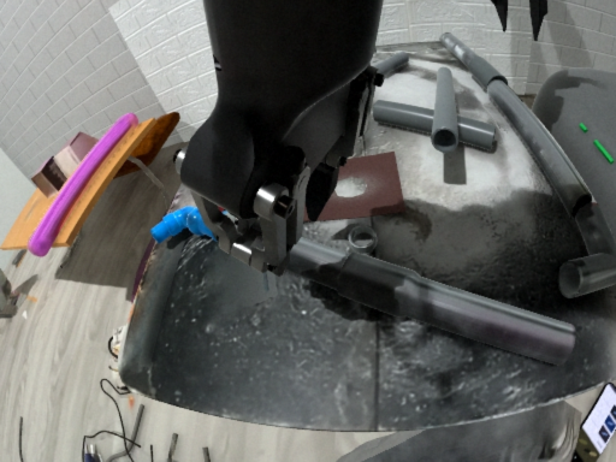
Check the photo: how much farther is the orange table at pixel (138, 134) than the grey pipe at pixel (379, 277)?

about 37.6 cm

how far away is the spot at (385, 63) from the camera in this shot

about 36.9 cm

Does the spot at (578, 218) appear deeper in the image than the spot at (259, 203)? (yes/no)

yes

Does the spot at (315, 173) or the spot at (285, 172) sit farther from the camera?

the spot at (315, 173)

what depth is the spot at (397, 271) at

about 16.8 cm

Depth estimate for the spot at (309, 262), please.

about 19.1 cm

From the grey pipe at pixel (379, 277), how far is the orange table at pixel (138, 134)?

about 61.6 cm

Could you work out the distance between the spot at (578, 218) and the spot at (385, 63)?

about 33.5 cm

